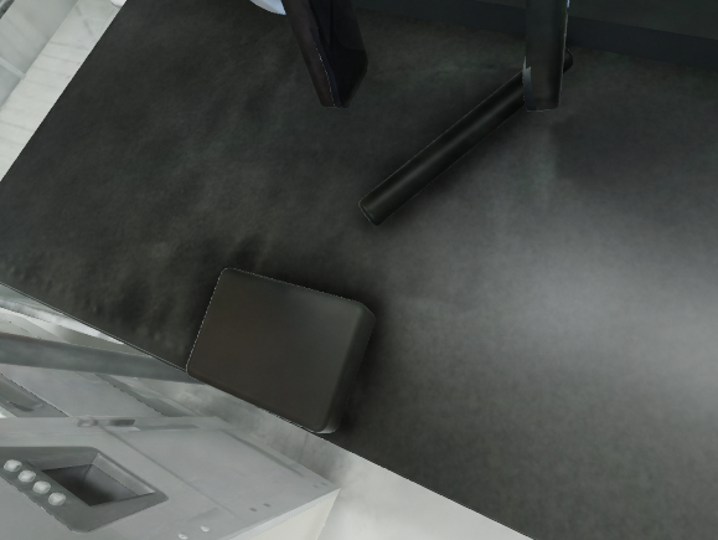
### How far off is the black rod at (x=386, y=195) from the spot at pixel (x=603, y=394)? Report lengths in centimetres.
8.3 centimetres

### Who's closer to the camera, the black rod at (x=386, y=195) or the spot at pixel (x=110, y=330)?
the black rod at (x=386, y=195)

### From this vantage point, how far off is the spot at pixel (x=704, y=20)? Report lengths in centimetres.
12.9 centimetres

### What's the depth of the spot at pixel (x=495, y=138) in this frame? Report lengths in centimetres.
15.4 centimetres

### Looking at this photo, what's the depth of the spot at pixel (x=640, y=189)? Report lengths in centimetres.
13.6 centimetres

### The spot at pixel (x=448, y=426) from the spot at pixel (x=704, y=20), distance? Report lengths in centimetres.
14.3 centimetres

